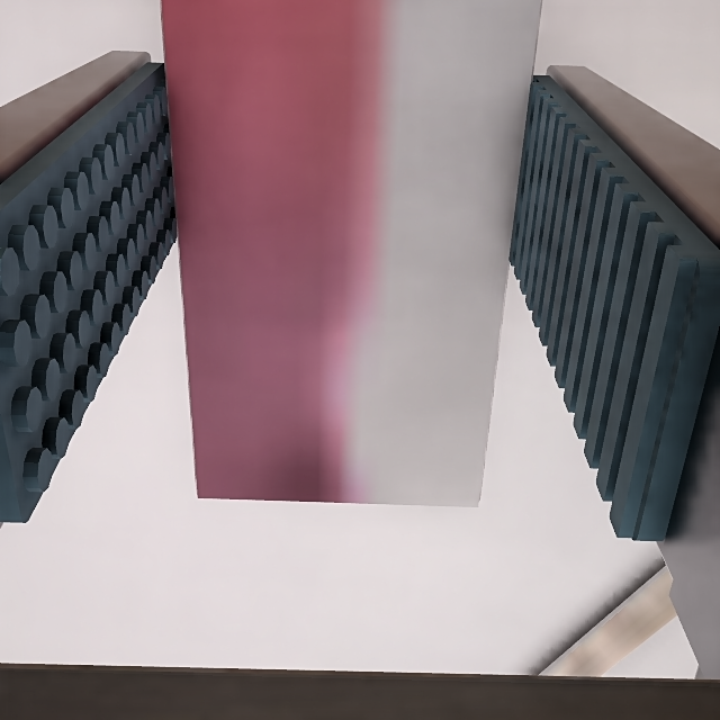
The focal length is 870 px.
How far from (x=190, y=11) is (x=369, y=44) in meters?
0.020

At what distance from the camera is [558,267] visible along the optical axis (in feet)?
0.278

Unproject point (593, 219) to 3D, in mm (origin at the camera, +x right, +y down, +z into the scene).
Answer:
(19, -12, 72)

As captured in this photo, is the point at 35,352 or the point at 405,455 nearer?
the point at 35,352

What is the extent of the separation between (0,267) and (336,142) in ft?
0.183

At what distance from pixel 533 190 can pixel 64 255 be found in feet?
0.170

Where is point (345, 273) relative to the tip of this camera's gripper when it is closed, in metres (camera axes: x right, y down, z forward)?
(0.000, 0.014, 0.002)

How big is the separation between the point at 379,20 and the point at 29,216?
51 millimetres

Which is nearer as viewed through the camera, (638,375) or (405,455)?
(638,375)

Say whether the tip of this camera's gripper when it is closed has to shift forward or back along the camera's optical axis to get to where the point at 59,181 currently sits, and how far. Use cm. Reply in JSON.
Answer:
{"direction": "back", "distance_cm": 4.1}

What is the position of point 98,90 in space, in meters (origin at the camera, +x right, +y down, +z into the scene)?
(-0.026, -0.026, 0.084)

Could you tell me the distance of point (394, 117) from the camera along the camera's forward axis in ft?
0.331

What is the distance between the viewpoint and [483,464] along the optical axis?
4.92 inches

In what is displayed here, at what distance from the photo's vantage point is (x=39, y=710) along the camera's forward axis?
2.1 centimetres

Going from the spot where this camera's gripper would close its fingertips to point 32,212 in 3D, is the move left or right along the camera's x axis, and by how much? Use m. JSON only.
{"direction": "left", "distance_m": 0.022}

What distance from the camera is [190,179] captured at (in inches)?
4.12

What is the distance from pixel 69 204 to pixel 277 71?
4.0 centimetres

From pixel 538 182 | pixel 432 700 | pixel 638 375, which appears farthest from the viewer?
pixel 538 182

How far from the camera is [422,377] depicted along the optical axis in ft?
0.386

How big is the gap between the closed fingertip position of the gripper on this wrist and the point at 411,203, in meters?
0.010

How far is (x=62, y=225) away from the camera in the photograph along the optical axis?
0.066 m

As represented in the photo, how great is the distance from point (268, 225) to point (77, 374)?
41 millimetres

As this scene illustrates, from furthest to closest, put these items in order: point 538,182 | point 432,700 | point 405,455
1. point 405,455
2. point 538,182
3. point 432,700

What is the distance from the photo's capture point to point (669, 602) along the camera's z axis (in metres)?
0.200

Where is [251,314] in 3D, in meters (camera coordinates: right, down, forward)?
(-0.014, -0.006, 0.113)

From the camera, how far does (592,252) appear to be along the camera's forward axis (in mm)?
72

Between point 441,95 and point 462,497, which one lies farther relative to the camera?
point 462,497
